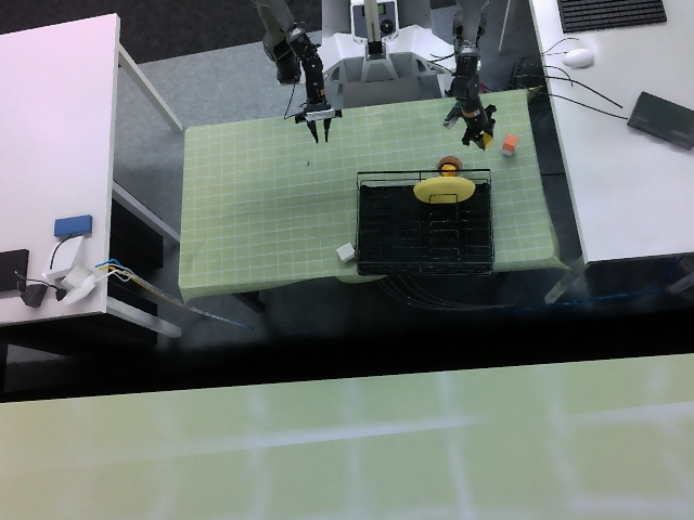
nearer of the mouse seen at (575, 61) and point (376, 102)	The mouse seen at (575, 61).
measured depth of the blue box seen at (62, 231)	1.76 m.
larger camera distance point (383, 111) or the black box seen at (654, 122)	Point (383, 111).
